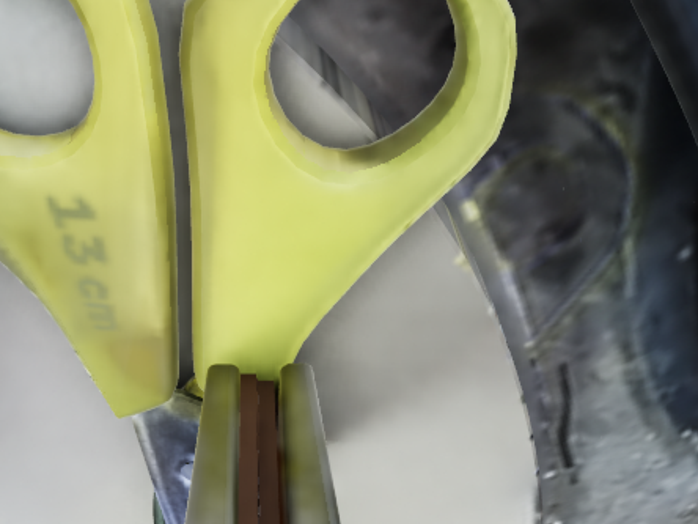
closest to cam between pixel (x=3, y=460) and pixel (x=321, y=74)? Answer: That would be pixel (x=321, y=74).
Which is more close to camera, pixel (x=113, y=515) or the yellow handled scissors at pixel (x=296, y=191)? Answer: That's the yellow handled scissors at pixel (x=296, y=191).
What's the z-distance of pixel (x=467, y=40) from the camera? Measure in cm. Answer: 6.6 cm.
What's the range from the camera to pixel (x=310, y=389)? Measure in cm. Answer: Looks like 8.4 cm.
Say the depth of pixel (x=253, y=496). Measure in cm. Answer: I'd say 7.1 cm.
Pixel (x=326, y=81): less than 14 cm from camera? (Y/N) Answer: Y.
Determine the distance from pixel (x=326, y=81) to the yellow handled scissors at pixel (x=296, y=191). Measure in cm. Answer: Close to 1.3 cm.
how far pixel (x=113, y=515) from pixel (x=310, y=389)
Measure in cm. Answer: Somewhere around 5.7 cm.
